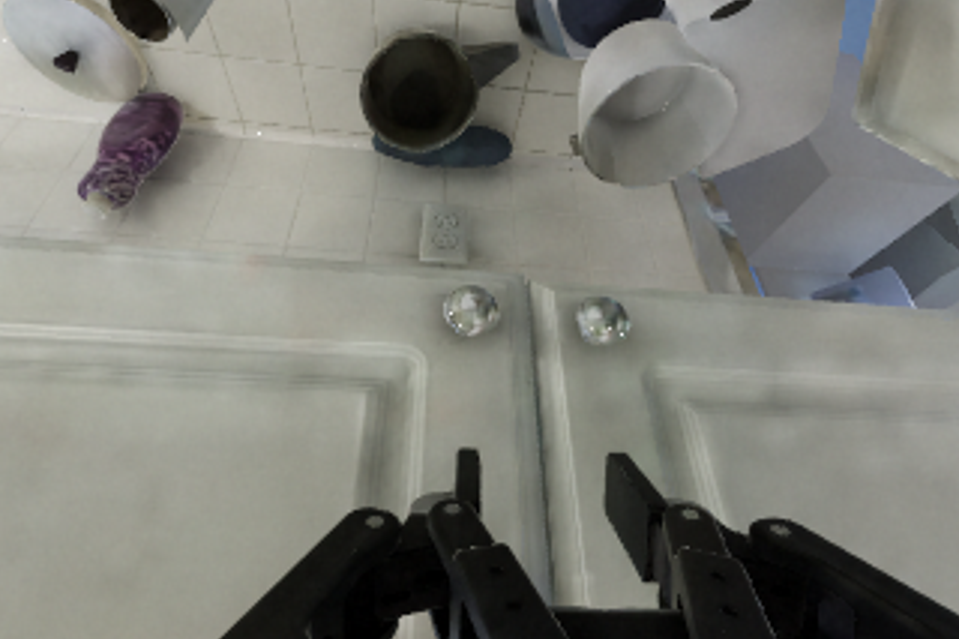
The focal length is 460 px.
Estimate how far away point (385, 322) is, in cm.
26.6
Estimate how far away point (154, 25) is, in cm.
38.4
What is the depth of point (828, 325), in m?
0.308
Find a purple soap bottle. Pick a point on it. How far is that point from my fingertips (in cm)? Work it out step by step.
Where the fingertips would meet: pixel (541, 479), depth ≈ 16.2 cm
Purple soap bottle: pixel (103, 190), depth ≈ 60.8 cm
Ahead = object depth - fingertip depth = 60.8 - 16.2 = 44.6 cm
Right of the fingertips ≈ -50.4 cm
Down from the fingertips ≈ -20.5 cm
Straight-line distance = √(ahead² + right² + down²) = √(44.6² + (-50.4)² + (-20.5)²) = 70.4 cm
